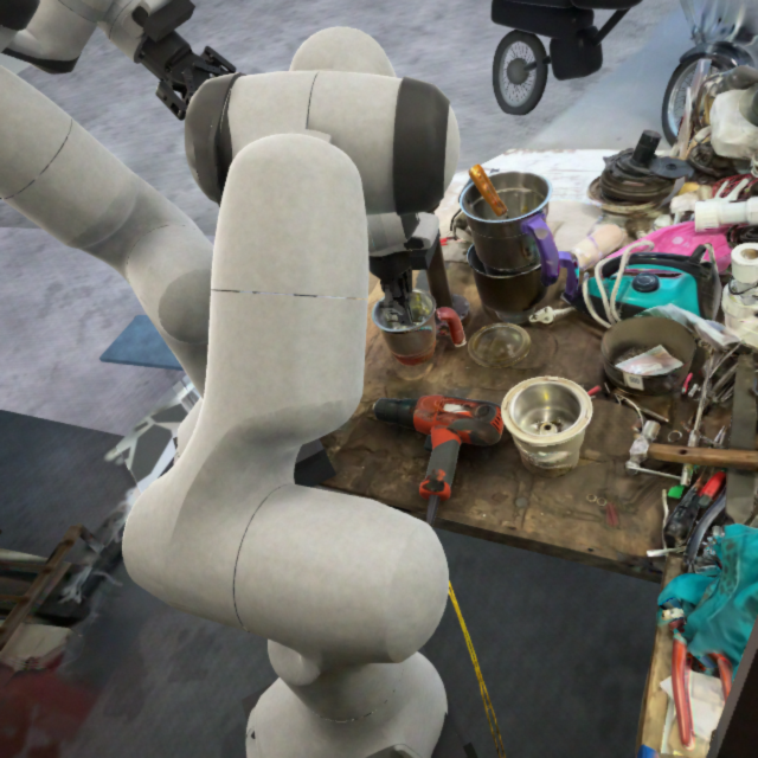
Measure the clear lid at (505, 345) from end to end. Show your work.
Real span: about 10.9 cm
Edge pixels: (468, 345), (530, 345)
Span in the image = 530 - 468 = 62 px
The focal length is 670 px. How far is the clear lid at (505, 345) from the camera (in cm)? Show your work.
Depth = focal length * real span / span in the image = 670 * 10.9 / 62 = 117.8 cm
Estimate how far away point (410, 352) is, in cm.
117.0
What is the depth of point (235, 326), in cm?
43.0
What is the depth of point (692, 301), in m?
1.050
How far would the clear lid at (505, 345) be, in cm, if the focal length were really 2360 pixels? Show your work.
Depth = focal length * real span / span in the image = 2360 * 10.9 / 62 = 414.9 cm
